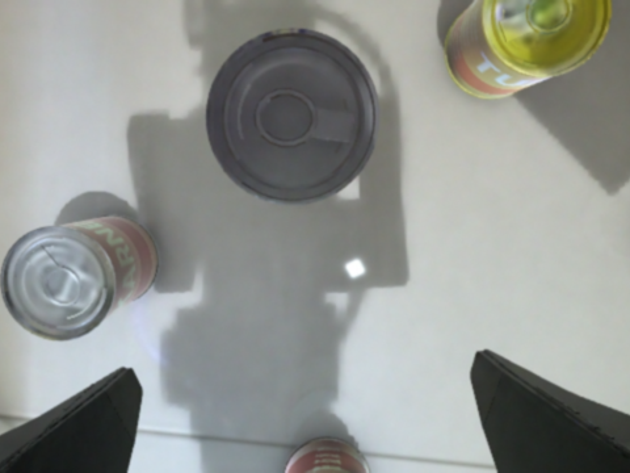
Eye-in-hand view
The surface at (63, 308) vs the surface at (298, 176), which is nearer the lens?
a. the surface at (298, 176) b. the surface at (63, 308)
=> a
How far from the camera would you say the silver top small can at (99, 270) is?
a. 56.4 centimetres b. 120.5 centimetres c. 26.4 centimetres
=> c
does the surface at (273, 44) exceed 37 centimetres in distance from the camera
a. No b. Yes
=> a
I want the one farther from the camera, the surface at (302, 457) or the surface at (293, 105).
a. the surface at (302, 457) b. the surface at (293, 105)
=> a
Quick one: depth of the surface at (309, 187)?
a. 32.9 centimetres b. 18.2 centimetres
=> b
